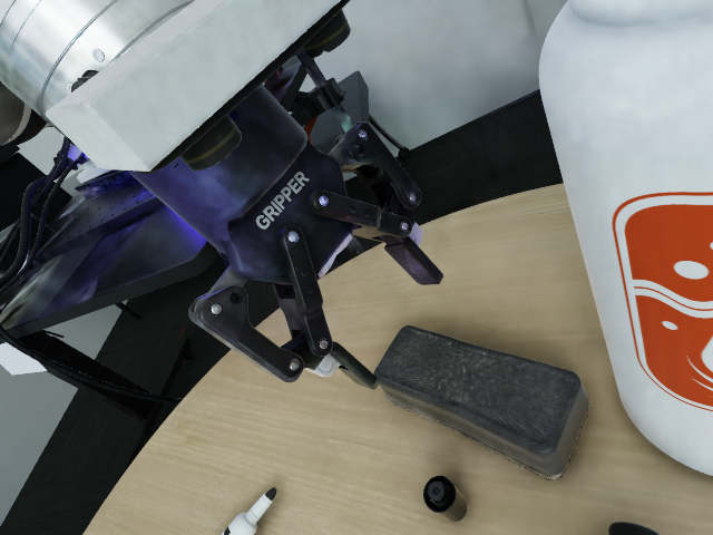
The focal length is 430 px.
| the black marker cap located at 451,505 real width | 2.7 cm |
| the black marker cap located at 451,505 observed depth | 22.1 cm |
